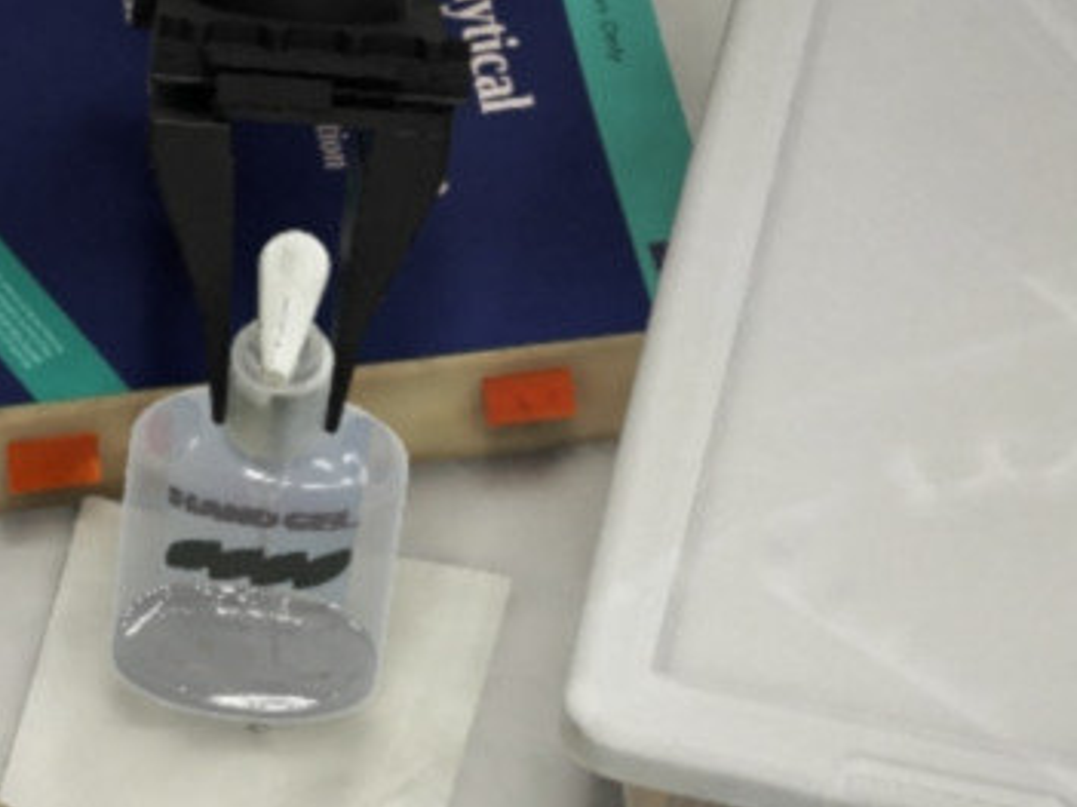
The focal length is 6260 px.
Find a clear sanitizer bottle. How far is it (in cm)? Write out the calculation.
Position in the image: (308, 606)
Opposite edges: (119, 542), (392, 572)
Apparent size = √((392 − 119)² + (572 − 542)²) = 275 px
Physical size ≈ 7.2 cm
Depth = focal length × physical size ÷ apparent size = 6260 × 7.2 ÷ 275 = 163.9 cm
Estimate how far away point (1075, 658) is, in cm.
158.7
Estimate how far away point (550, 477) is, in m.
1.77
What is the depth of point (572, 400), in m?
1.75
